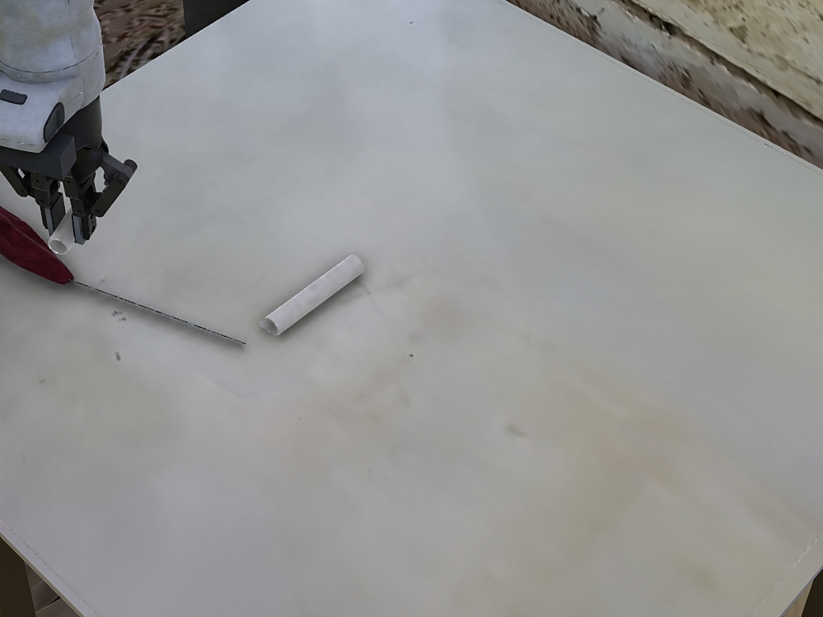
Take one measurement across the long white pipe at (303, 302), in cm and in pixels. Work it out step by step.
True size ≈ 11.0 cm
Endpoints: (266, 330), (360, 260)
Size in the image = √((360 - 266)² + (330 - 260)²) = 117 px
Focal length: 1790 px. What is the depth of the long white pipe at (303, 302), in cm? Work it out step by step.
Depth = focal length × true size / size in the image = 1790 × 11.0 / 117 = 168.3 cm
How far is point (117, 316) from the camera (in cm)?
158.2
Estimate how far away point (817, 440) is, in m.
1.509
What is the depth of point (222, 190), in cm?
169.6
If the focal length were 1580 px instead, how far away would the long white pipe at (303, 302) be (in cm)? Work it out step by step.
Depth = focal length × true size / size in the image = 1580 × 11.0 / 117 = 148.5 cm
